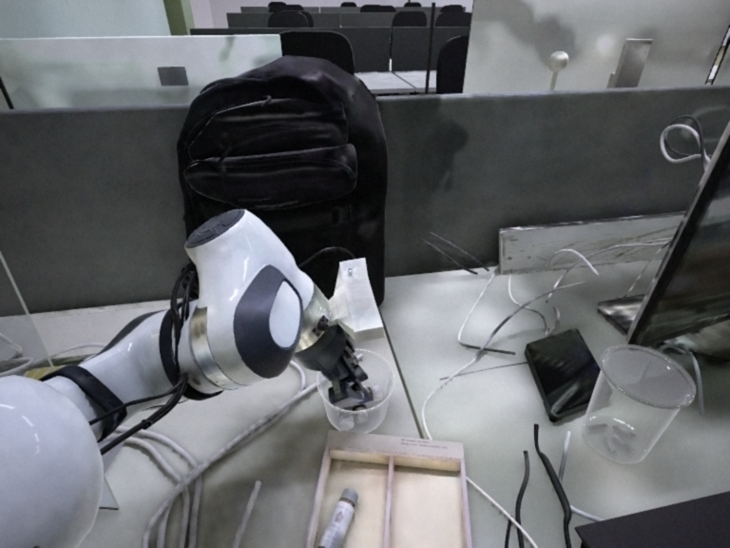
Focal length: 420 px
greater camera distance (the small bottle at pixel column 341, row 507, the black box at pixel column 566, row 377): The black box
depth at the clear container at pixel column 604, row 425: 58.2 centimeters
distance from camera to the white cables at pixel column 275, row 412: 64.9 centimeters
the surface at column 556, row 371 distance from viewpoint: 70.7 centimeters
camera depth of the surface at column 78, row 111: 68.4 centimeters
